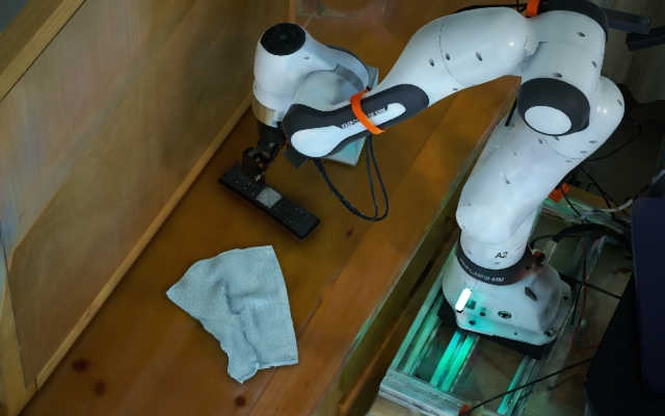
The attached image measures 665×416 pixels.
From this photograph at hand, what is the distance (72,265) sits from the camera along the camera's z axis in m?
3.25

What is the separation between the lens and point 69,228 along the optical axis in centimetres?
316.3

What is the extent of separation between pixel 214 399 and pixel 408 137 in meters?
0.63

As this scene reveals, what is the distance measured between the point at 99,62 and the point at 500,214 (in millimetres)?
679

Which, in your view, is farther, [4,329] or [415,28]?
[415,28]

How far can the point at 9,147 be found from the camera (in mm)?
2830

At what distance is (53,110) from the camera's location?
291.1 centimetres

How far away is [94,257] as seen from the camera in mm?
3317

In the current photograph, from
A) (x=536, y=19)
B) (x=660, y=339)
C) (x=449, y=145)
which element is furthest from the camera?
(x=449, y=145)

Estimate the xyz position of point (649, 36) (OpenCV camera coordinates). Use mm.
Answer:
(504, -272, 3312)

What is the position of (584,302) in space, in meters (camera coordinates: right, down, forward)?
(0.438, 0.163, 3.622)

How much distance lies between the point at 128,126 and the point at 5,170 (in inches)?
15.01

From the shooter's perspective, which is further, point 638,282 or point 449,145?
point 449,145

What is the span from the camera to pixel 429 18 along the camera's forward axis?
12.622 ft

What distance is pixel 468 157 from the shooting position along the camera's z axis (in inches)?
144.36

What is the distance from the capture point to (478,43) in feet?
9.84

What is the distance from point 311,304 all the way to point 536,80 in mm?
691
